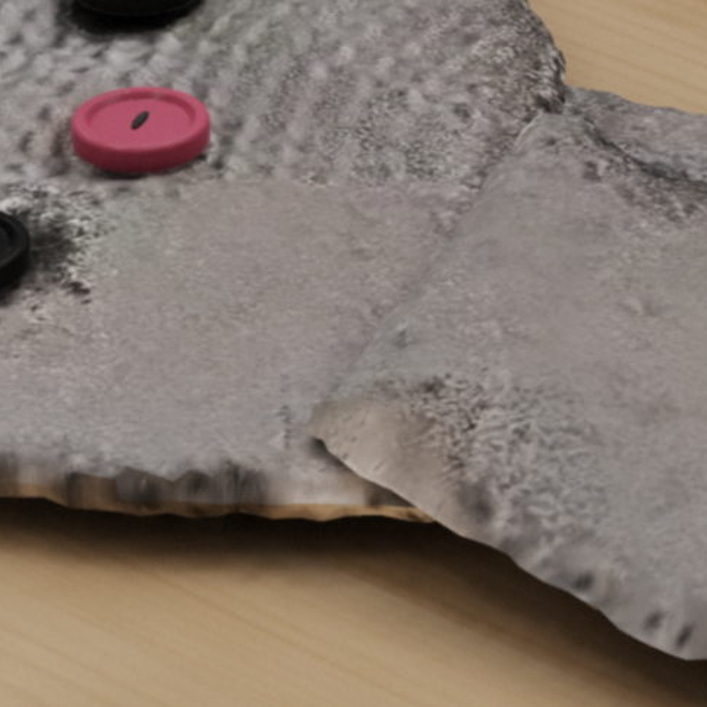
In terms of distance to the camera, which is greater: the surface at x=264, y=65 or the surface at x=106, y=619?
surface at x=264, y=65
please estimate depth for the gray crocheted animal located at x=155, y=308
(Unit: millimeters) Digits only.
645
What's the depth of the surface at x=315, y=349 in this frame, in millimeters? Digits only.
637
